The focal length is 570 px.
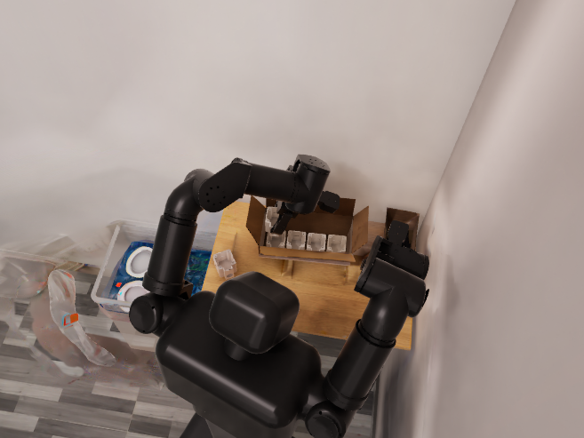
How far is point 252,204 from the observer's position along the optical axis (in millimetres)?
1674

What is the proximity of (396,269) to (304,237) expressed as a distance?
2.333ft

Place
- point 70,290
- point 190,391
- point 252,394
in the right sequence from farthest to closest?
point 70,290, point 190,391, point 252,394

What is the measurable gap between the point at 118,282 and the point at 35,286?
625mm

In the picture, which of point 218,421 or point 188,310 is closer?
point 188,310

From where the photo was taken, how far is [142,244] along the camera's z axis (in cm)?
220.6

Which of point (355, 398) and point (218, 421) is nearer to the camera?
point (355, 398)

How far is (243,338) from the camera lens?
1.08 metres

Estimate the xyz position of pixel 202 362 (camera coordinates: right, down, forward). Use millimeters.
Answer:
(-184, 294, 1160)

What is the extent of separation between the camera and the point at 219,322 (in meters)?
1.10

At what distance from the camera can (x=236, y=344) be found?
1.16 m

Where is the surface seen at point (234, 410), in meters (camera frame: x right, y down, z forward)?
(-0.118, 0.390, 1.156)

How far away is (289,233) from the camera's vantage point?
1.76 meters

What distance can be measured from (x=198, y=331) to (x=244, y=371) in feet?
0.44

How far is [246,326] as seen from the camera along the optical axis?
1079 mm

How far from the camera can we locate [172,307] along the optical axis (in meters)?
1.25

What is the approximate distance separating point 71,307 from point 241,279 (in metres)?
1.32
